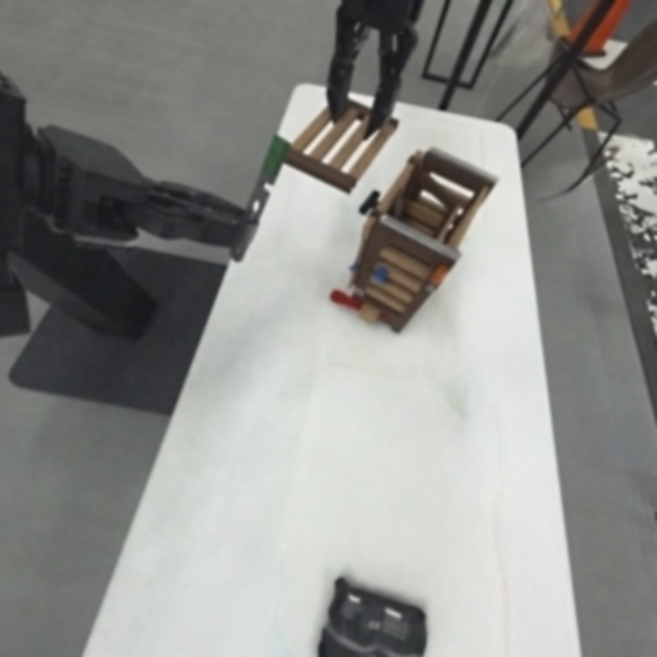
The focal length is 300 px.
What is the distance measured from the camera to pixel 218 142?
5.751 feet

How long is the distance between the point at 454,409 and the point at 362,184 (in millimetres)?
511

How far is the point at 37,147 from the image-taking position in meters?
0.186

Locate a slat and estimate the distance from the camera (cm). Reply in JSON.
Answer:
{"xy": [406, 170], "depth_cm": 40.3}

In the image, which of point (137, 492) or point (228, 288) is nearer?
point (228, 288)

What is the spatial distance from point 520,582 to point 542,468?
0.160 meters

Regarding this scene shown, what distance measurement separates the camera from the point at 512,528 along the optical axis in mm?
431

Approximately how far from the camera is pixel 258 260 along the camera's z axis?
22.49 inches

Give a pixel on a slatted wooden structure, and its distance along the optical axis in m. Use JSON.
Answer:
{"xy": [303, 141], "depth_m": 0.416}

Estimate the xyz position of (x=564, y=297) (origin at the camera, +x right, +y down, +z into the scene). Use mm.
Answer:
(1208, -159, 1529)

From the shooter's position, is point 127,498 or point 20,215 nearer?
point 20,215

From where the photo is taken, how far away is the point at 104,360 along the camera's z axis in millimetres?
948

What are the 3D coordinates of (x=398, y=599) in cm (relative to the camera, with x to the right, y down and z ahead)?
(9.0, 35.2, 38.7)

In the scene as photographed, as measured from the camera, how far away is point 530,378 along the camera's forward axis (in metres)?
0.526

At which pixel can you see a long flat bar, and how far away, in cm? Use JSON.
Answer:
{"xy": [274, 151], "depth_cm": 30.0}

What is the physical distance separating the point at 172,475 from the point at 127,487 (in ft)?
2.848

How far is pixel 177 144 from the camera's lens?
1.718 meters

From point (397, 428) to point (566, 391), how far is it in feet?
4.227

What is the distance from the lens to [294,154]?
15.92 inches

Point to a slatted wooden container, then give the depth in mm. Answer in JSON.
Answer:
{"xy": [433, 186], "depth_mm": 425}

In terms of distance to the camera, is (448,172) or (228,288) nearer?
(448,172)
